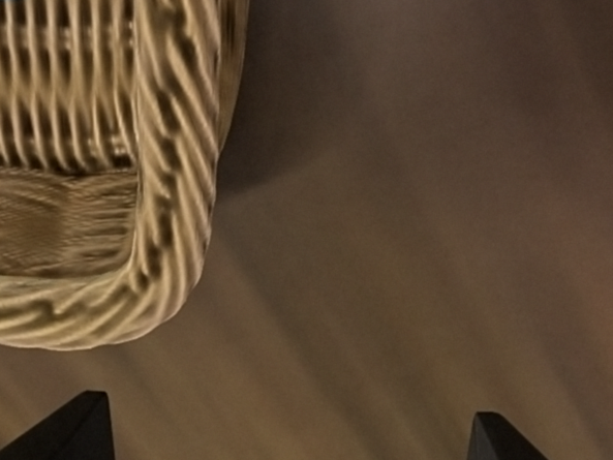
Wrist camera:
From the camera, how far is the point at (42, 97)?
24.1 cm.

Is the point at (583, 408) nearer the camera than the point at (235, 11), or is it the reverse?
The point at (235, 11).

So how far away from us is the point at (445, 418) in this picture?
28.2 cm.

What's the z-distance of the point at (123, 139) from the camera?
24.1 cm.

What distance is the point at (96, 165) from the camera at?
24.5 cm.

